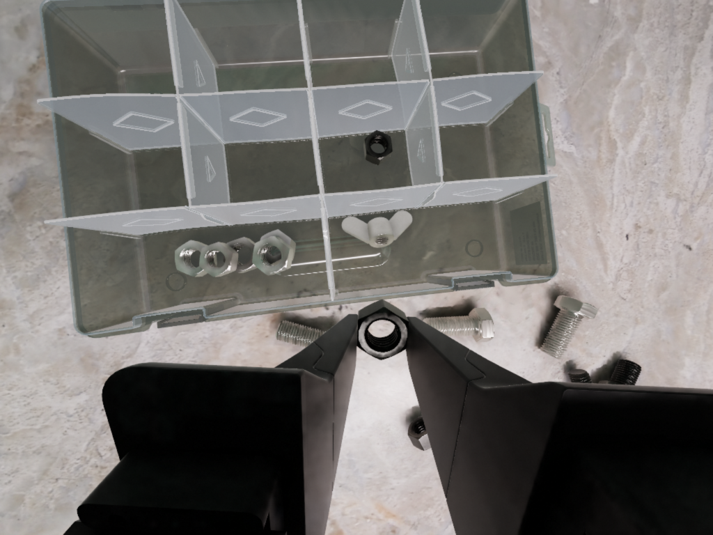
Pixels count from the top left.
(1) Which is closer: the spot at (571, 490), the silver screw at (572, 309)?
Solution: spot at (571, 490)
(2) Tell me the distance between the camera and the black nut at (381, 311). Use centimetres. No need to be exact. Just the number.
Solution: 10
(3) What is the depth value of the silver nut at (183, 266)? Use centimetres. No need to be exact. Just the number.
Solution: 18
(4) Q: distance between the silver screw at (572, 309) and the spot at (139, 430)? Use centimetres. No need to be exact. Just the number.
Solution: 25
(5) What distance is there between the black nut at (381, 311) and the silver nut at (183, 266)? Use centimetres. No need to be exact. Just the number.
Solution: 16
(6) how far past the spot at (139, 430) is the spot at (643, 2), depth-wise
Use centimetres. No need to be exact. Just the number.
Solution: 19
